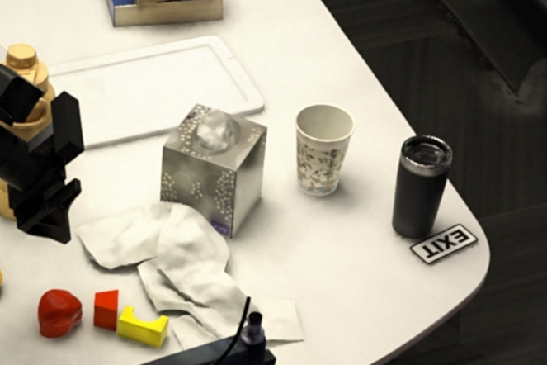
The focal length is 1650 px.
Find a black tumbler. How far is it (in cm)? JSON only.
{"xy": [410, 183], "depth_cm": 229.4}
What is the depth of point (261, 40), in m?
2.702
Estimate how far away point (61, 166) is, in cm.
202.9
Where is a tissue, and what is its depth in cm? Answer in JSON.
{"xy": [214, 124], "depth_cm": 229.2}
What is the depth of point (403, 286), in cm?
229.6
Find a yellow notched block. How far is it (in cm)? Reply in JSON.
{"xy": [126, 324], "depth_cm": 216.7}
